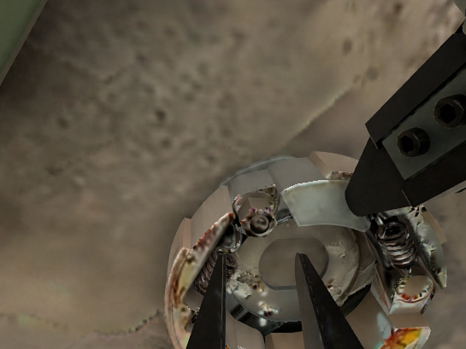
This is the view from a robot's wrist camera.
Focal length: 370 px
With the gripper as reference, the spot at pixel 186,286 sits to the left.
The separation between the fingertips and the spot at pixel 409,239 measures 57 millimeters.
In the pointing direction, the distance still to close between the jaws and the spot at pixel 179,277 is 10 millimeters.
